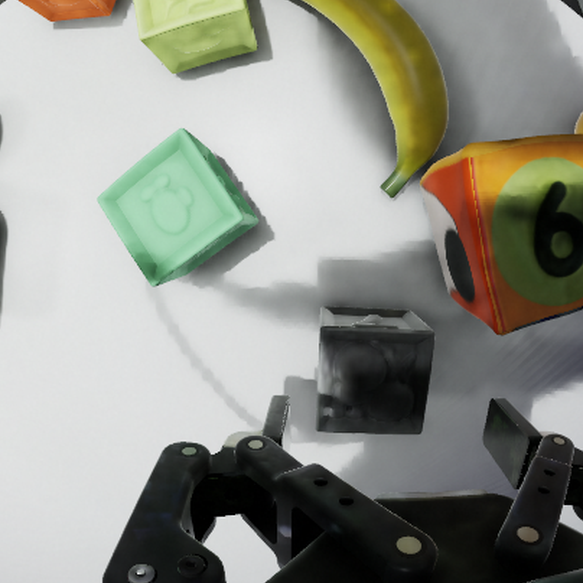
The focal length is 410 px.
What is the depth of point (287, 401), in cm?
14.8
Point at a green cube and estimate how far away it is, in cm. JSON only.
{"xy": [159, 218], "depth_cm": 17.5}
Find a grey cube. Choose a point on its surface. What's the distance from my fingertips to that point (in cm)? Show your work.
Where the fingertips would meet: at (387, 406), depth ≈ 17.0 cm
Grey cube: at (364, 360), depth ≈ 18.7 cm
Forward = object depth - fingertip depth = 18.7 - 17.0 = 1.7 cm
Right of the fingertips ≈ -0.8 cm
Down from the fingertips ≈ -1.9 cm
Distance = sqrt(forward^2 + right^2 + down^2) = sqrt(1.7^2 + (-0.8)^2 + (-1.9)^2) = 2.7 cm
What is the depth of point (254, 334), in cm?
24.2
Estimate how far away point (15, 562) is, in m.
0.318
